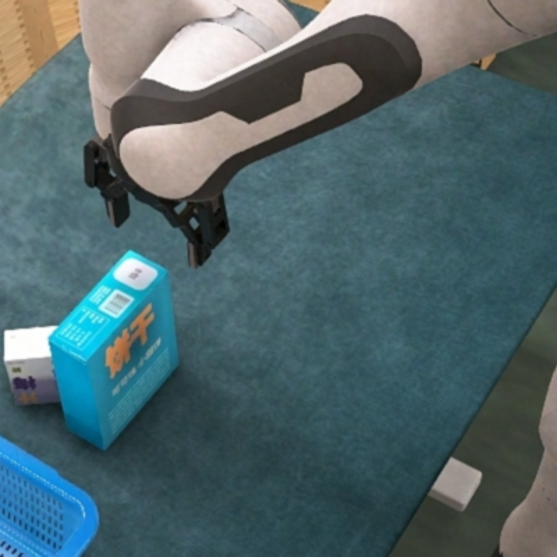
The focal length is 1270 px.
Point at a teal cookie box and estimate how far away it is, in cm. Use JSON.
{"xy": [110, 330], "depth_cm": 123.8}
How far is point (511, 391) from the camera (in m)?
2.192
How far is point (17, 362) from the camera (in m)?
1.326
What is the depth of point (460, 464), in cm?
207.5
